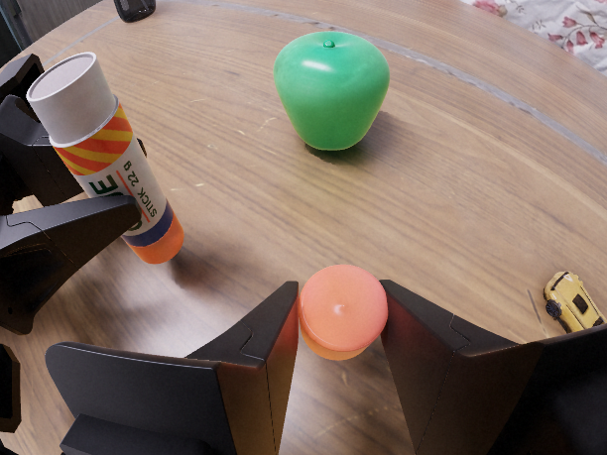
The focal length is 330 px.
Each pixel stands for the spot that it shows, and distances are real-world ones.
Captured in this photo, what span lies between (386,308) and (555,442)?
0.064 metres

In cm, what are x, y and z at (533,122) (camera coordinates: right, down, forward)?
(21.0, -9.5, 23.5)

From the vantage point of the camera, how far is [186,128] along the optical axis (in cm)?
23.4

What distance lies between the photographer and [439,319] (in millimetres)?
70

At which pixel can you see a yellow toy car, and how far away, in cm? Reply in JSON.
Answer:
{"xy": [570, 287], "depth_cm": 14.6}

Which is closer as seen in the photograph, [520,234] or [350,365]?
[350,365]

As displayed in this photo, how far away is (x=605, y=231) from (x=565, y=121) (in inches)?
5.13

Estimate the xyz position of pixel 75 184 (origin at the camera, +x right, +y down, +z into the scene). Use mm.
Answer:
(-105, -20, 124)

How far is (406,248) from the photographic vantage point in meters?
0.176

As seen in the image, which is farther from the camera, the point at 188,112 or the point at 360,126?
the point at 188,112

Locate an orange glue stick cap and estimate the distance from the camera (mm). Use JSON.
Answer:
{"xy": [337, 308], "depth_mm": 92}

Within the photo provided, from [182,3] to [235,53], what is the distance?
0.797 feet

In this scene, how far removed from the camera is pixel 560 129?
233mm

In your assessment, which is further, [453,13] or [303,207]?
[453,13]

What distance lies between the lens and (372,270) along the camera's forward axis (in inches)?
6.68

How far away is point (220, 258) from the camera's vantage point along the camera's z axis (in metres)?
0.176

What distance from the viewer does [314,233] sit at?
0.182m

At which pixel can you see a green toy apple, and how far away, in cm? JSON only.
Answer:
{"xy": [318, 81], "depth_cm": 15.5}

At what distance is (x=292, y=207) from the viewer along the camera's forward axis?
0.629ft

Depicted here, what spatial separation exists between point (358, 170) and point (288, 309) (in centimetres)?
14.4
